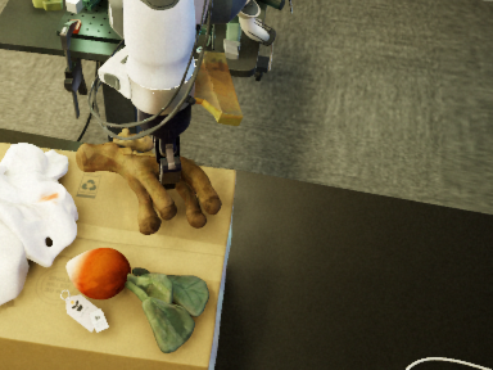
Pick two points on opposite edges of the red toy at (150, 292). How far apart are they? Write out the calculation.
Physical size ≈ 17.3 cm
Opposite edges: (91, 249), (195, 324)
Size in the image = √((195 − 91)² + (324 − 249)²) = 128 px
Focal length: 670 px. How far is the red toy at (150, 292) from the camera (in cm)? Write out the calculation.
Depth = focal length × physical size ÷ size in the image = 670 × 17.3 ÷ 128 = 90.6 cm
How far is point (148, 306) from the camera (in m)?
0.88
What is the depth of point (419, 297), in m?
1.23
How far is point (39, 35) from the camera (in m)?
1.51
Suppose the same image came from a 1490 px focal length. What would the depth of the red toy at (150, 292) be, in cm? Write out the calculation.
Depth = focal length × physical size ÷ size in the image = 1490 × 17.3 ÷ 128 = 201.4 cm
